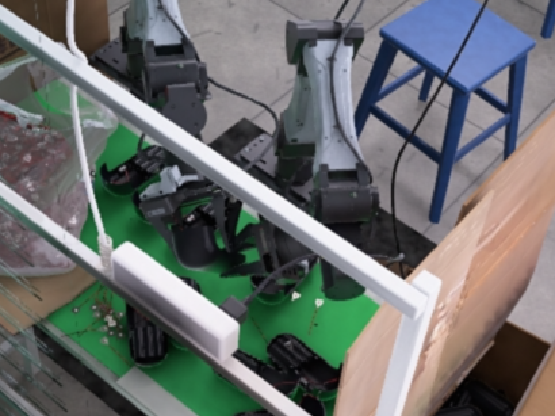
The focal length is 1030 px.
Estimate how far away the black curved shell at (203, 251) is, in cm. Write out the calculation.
Actual span ≈ 6.3 cm
Endpoints: (198, 270), (211, 226)
Span in pixels = √((211 − 198)² + (270 − 226)²) = 46 px
Distance from the camera = focal length × actual span / span in pixels = 1030 × 6.3 / 46 = 141.1 cm
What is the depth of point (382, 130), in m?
2.963
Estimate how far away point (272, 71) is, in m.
3.062
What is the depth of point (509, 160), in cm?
120.8
